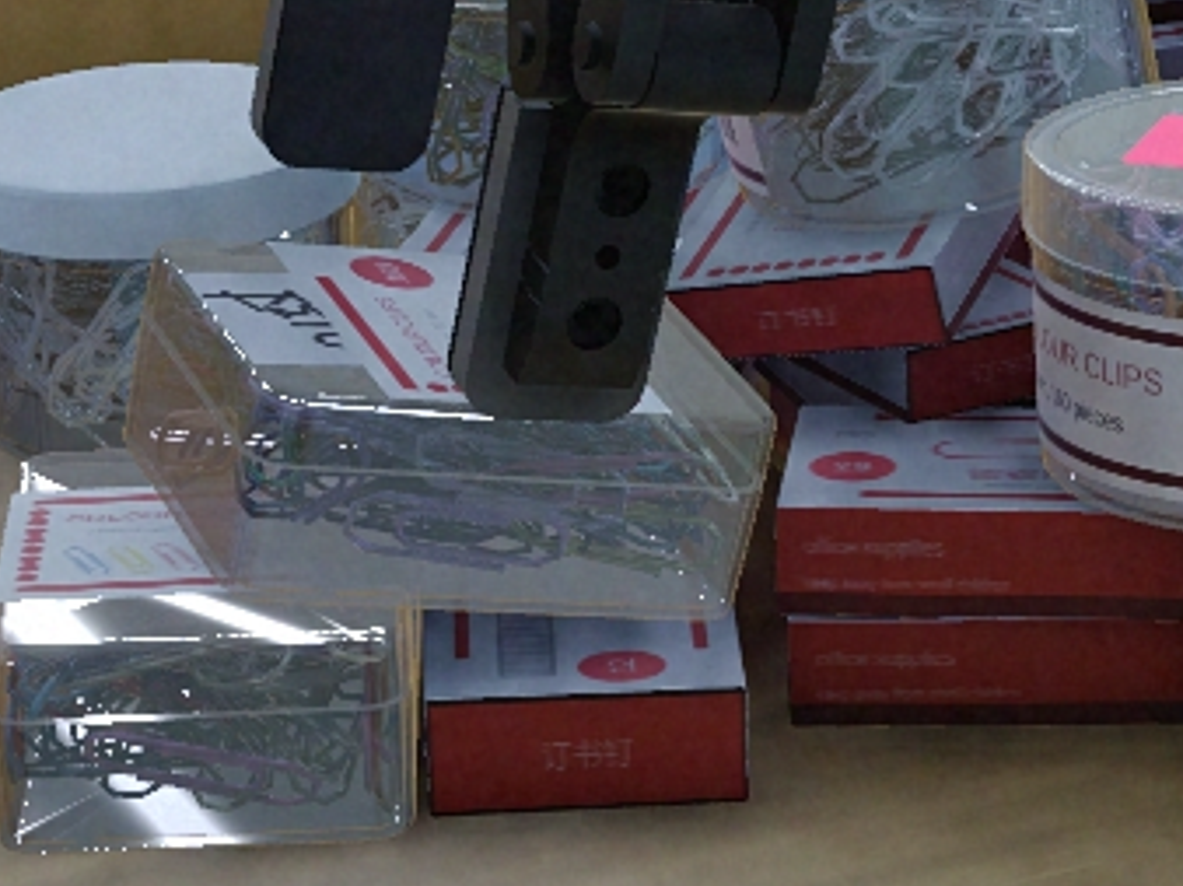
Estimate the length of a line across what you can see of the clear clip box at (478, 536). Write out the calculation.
Actual span ~ 7.7 cm
Edges: (122, 437), (730, 606)
Apparent span = sqrt((730 - 122)**2 + (606 - 437)**2) = 631 px
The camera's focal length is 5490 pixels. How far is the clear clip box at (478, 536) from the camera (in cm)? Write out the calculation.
Distance = focal length * actual span / apparent span = 5490 * 7.7 / 631 = 67.0 cm
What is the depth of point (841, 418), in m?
0.697
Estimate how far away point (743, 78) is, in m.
0.583
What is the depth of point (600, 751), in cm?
65.5
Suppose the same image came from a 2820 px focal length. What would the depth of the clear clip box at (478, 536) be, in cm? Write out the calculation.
Distance = focal length * actual span / apparent span = 2820 * 7.7 / 631 = 34.4 cm
